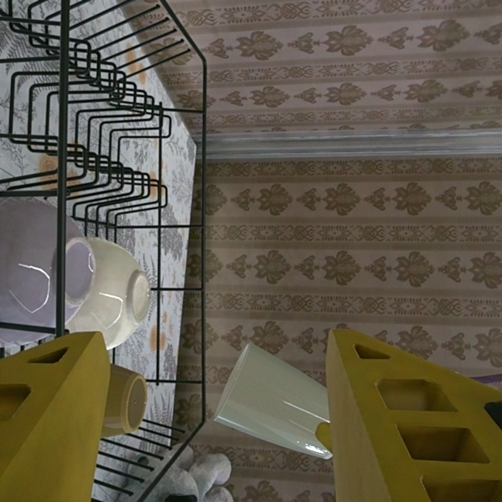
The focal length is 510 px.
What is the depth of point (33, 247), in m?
0.335
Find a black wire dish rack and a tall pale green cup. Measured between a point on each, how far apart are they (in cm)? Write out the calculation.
Black wire dish rack: pixel (60, 304), depth: about 29.7 cm
Tall pale green cup: pixel (292, 408), depth: about 45.9 cm
Difference across the image: about 18.6 cm
Depth difference = 45.9 - 29.7 = 16.2 cm
Straight-line distance = sqrt(difference across the image^2 + depth difference^2) = sqrt(18.6^2 + 16.2^2) = 24.7 cm
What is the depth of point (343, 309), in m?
0.957
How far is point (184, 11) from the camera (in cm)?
71.2
